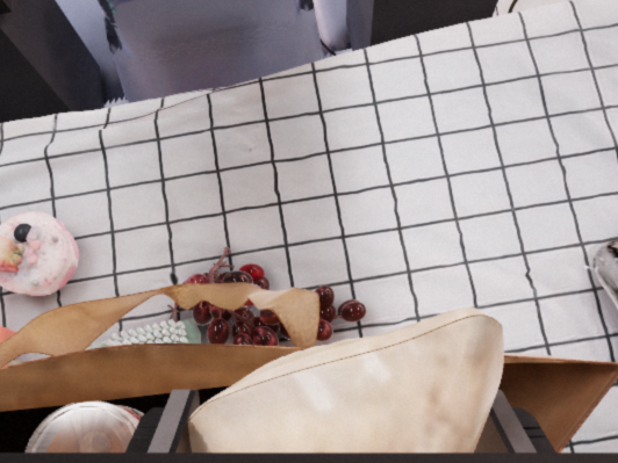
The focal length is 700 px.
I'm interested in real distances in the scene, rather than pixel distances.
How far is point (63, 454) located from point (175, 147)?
23.05 inches

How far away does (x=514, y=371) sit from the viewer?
0.439 metres

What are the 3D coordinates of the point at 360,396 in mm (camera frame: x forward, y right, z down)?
(157, 12, 37)

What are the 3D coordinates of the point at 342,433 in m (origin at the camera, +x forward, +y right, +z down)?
(0.156, 0.007, 0.045)

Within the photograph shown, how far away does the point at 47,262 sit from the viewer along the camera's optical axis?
0.551 metres

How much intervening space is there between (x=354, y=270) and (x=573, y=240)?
181 mm

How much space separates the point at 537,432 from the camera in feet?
0.584

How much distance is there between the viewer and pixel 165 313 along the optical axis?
0.576 metres

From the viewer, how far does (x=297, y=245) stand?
58.4 cm

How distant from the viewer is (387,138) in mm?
607

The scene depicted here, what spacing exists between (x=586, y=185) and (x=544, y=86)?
0.094 metres

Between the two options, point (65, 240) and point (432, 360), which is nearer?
point (432, 360)

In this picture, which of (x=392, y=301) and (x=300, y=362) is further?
(x=392, y=301)

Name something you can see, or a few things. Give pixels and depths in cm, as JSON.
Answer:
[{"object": "round pink toy", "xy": [13, 250], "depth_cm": 54.7}]

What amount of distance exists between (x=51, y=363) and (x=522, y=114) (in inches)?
17.67

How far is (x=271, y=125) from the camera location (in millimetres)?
614

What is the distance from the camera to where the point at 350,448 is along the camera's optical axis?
0.509 ft

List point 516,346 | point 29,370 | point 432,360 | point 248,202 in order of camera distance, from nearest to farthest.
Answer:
point 432,360, point 29,370, point 516,346, point 248,202
